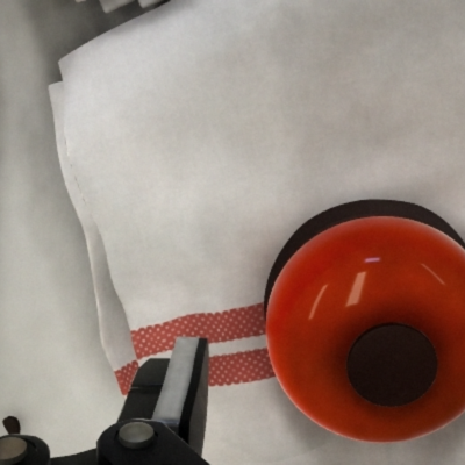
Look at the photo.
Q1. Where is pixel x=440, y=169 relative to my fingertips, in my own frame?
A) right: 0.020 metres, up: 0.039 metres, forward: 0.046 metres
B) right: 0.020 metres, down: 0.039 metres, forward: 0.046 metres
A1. A

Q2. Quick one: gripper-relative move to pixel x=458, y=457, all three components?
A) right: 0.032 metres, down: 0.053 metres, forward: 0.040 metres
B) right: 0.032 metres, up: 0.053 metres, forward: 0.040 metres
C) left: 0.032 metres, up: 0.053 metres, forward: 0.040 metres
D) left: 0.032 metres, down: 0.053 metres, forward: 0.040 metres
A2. A

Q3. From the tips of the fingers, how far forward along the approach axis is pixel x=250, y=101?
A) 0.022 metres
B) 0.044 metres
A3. B

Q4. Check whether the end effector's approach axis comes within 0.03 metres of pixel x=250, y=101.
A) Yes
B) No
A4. B

